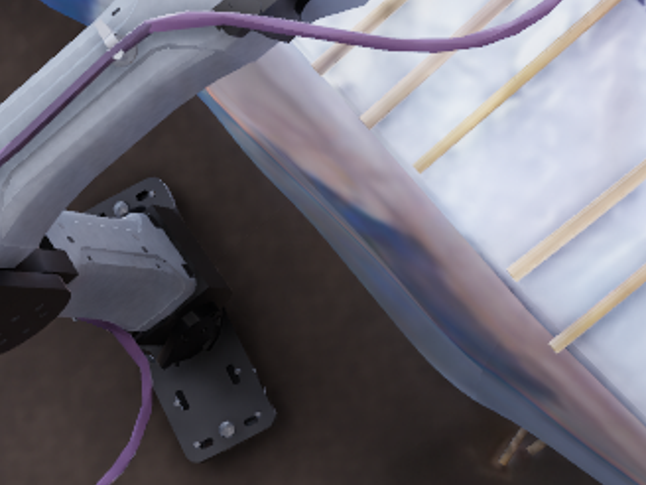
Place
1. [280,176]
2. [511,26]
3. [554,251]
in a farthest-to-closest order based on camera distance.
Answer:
[280,176] > [554,251] > [511,26]

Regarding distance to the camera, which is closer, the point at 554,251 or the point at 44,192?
the point at 44,192

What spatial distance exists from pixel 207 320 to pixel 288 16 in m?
0.392

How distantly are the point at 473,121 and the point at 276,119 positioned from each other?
0.140 m

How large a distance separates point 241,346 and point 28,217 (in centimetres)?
44.7

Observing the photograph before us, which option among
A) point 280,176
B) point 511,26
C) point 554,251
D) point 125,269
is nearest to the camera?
point 511,26

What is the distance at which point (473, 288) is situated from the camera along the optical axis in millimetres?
1127

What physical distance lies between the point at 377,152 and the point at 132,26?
226 mm

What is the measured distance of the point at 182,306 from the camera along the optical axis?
127.8 cm

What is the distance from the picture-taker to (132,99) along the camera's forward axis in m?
0.953

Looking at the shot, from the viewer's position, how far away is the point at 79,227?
1153 mm

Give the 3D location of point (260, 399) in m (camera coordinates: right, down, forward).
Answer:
(-0.043, 0.108, 1.403)

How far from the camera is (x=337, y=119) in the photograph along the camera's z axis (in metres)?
1.148

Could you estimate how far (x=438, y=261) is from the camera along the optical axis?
1139 mm

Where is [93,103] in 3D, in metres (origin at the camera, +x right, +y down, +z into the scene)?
(-0.108, -0.065, 0.956)

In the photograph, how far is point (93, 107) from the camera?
0.957m

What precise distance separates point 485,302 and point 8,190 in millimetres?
292

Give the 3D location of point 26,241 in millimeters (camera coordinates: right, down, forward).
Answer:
(-146, -1, 998)

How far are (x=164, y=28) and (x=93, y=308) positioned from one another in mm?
306

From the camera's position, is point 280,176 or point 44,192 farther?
point 280,176

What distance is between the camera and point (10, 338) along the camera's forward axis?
42.10 inches

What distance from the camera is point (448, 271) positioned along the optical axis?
1.137m

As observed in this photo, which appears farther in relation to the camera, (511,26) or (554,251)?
(554,251)
